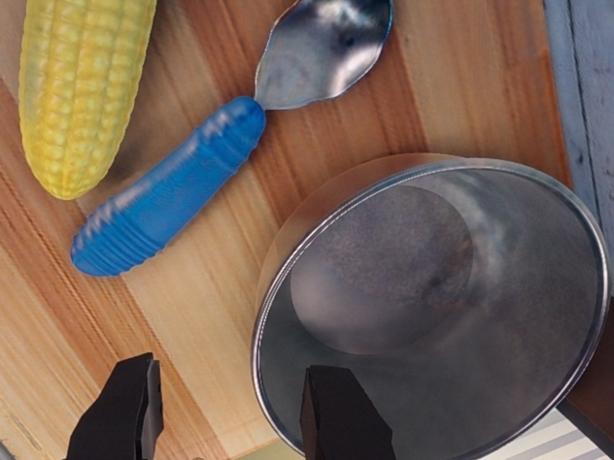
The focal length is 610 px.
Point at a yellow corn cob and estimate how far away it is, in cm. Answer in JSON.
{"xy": [85, 67], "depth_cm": 15.4}
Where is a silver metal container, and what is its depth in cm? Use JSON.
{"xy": [426, 254], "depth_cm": 23.0}
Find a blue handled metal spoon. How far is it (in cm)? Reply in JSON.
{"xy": [120, 233], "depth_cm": 19.3}
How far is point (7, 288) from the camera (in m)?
0.21
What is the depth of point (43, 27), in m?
0.15
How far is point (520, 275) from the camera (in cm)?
22.7
